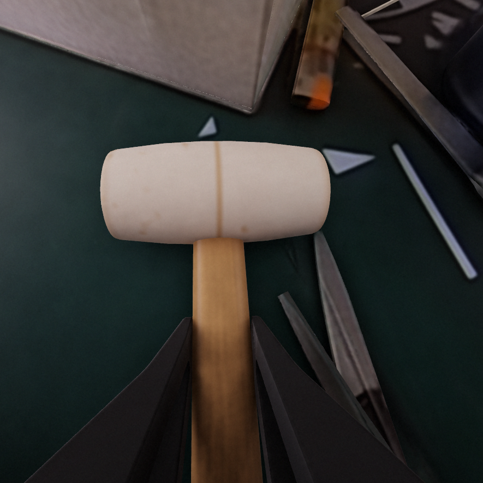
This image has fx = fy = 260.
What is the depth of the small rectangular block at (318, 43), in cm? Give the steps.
Physical span ≈ 2.2 cm
Opposite edges: (304, 40), (339, 48)
Span in pixels = √((339 − 304)² + (48 − 40)²) = 36 px
Distance from the camera = focal length × physical span / span in pixels = 260 × 2.2 / 36 = 15.9 cm
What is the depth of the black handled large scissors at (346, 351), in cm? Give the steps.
Physical span ≈ 1.7 cm
Opposite edges: (332, 357), (366, 345)
Span in pixels = √((366 − 332)² + (357 − 345)²) = 36 px
Distance from the camera = focal length × physical span / span in pixels = 260 × 1.7 / 36 = 12.3 cm
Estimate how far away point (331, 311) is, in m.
0.126
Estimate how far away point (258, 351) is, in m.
0.083
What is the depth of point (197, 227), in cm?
9.7
